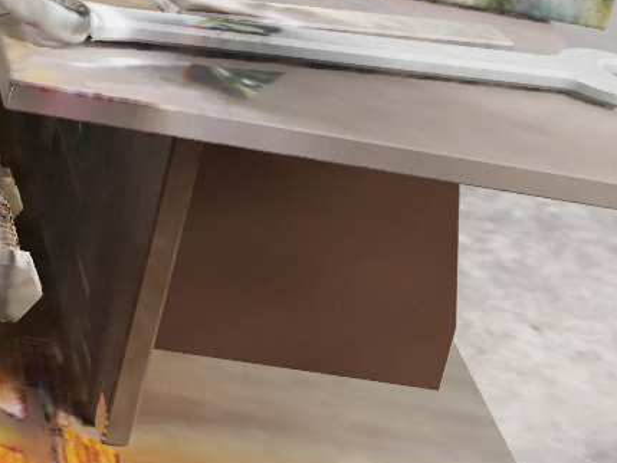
I'd like the distance from the camera to the silver combination spanner at pixel (599, 85). Round it. Say it as you would aloud. Answer: One hundred twenty-eight centimetres.
How far is the surface at (450, 190) from where the picture was taken? Round it. Say it as you would aloud. Answer: One hundred thirty-seven centimetres.
How much is the distance from the threaded metal bolt at pixel (7, 291) to the silver combination spanner at pixel (599, 85)? Round it. Say it as you would aloud. Answer: Twenty-five centimetres.
How much distance separates the camera from the surface at (197, 249)? Round it. Say it as you would aloud. Answer: One hundred thirty-six centimetres.
Looking at this photo, what's the depth of the surface at (321, 61)? Round it. Say it as you would aloud. Answer: One hundred twenty-four centimetres.
How much distance lies between the surface at (272, 271) and the surface at (321, 61), point to point? Round it. Say it as you would aloud. Answer: Sixteen centimetres.
Estimate the camera's range to the threaded metal bolt at pixel (7, 291). Round it. Say it as you would aloud. Answer: One hundred nineteen centimetres.
How much distance separates the camera from the surface at (528, 5)? Round it. Say it as you would aloud. Answer: One hundred thirty-six centimetres.
